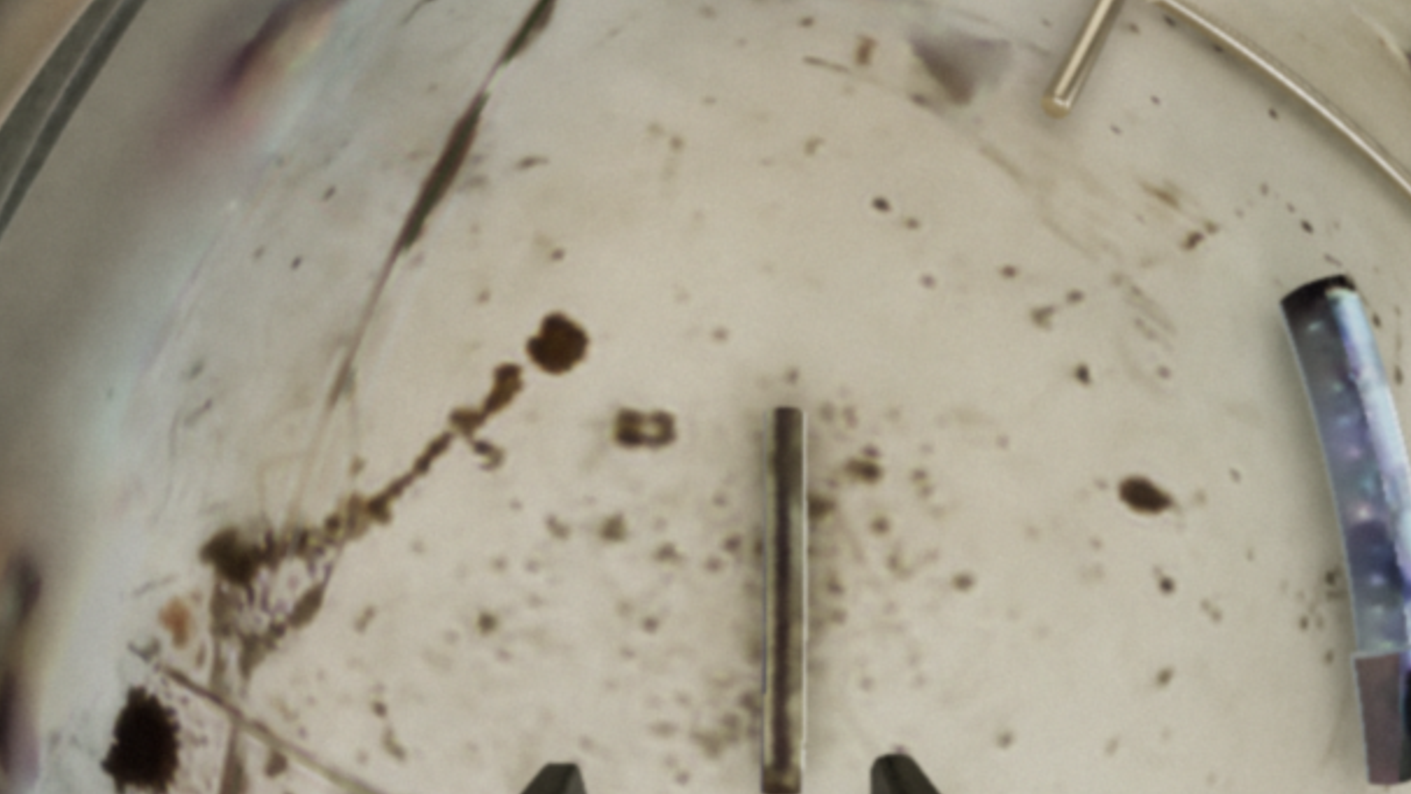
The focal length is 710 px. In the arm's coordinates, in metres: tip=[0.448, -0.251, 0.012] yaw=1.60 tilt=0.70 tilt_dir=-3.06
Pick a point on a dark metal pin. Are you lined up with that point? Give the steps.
Dark metal pin: pixel (785, 573)
Going straight down, the gripper lands at: (736, 732)
Gap right in the image ≈ 0.011 m
Gap up in the image ≈ 0.035 m
Image right, in the arm's axes = (cos(yaw), sin(yaw)) = (cos(1.60), sin(1.60)) = (-0.029, 1.000)
Image up, in the arm's axes = (-sin(yaw), cos(yaw)) = (-1.000, -0.029)
Move = gap right * image right + gap up * image up = 0.011 * (-0.029, 1.000) + 0.035 * (-1.000, -0.029) = (-0.035, 0.010) m
Target = tip + move = (0.448, -0.251) + (-0.035, 0.010) = (0.413, -0.241) m
Length of the move = sqrt((-0.035)^2 + 0.010^2) = 0.036 m
Lined up (within 0.02 m)? 0.036 >= 0.02, so no
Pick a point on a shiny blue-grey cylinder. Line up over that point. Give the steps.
Shiny blue-grey cylinder: pixel (1393, 571)
Going straight down, the gripper lands at: (736, 732)
Gap right in the image ≈ 0.171 m
Gap up in the image ≈ 0.027 m
Image right, in the arm's axes = (cos(yaw), sin(yaw)) = (cos(1.60), sin(1.60)) = (-0.029, 1.000)
Image up, in the arm's axes = (-sin(yaw), cos(yaw)) = (-1.000, -0.029)
Move = gap right * image right + gap up * image up = 0.171 * (-0.029, 1.000) + 0.027 * (-1.000, -0.029) = (-0.032, 0.170) m
Target = tip + move = (0.448, -0.251) + (-0.032, 0.170) = (0.416, -0.081) m
Length of the move = sqrt((-0.032)^2 + 0.170^2) = 0.173 m
Lined up already (within 0.02 m)? 0.173 >= 0.02, so no
